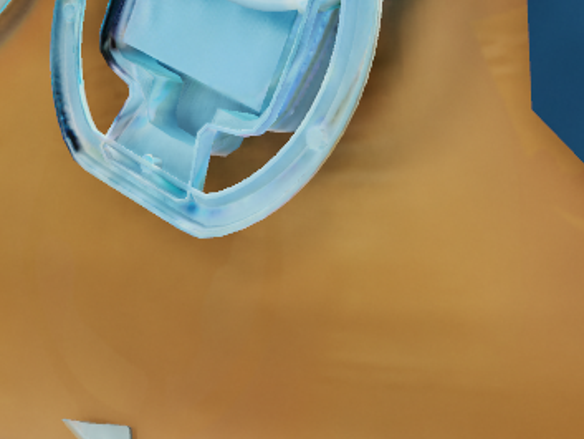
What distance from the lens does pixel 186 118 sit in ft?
1.259

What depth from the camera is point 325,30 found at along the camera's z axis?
1.151 ft

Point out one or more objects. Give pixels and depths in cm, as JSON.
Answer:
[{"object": "light blue wheel-shaped component", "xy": [205, 77], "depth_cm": 36.4}]

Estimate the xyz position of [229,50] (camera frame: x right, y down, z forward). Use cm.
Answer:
(-1.5, -4.0, 36.0)

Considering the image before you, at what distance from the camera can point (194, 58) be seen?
0.367 metres

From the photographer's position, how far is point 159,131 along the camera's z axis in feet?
1.230

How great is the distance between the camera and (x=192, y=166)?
360 mm

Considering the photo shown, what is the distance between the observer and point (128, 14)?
0.386m

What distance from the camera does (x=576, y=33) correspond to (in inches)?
12.18

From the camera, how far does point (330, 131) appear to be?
33.7cm
